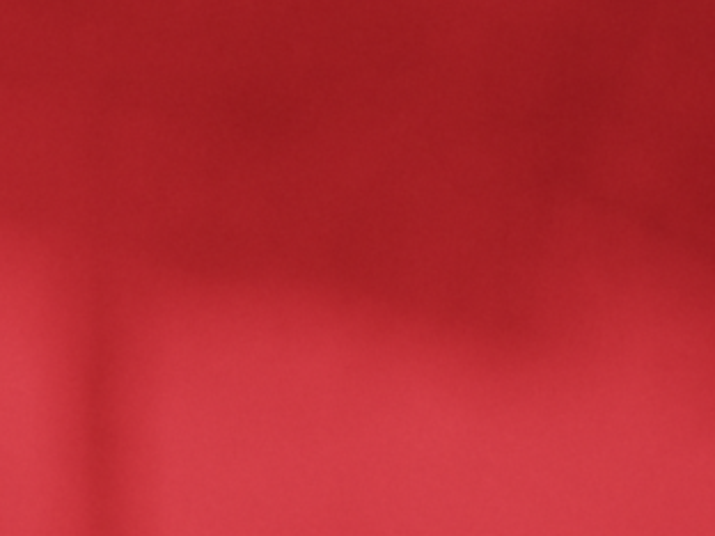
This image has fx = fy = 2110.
camera to pixel (635,8) longer than camera to pixel (99,514)?
no
Depth of pixel (521,117) from the viewer?
21.2 cm
does pixel (578,278) exceed 13 cm in distance from the camera
yes
What distance separates pixel (99,514) from pixel (578,278)?
7.3 cm
Find the distance between pixel (248,367) and the camera.
23.9 cm
Checking: how far is pixel (429,358) from my camera right now?
22.4 cm
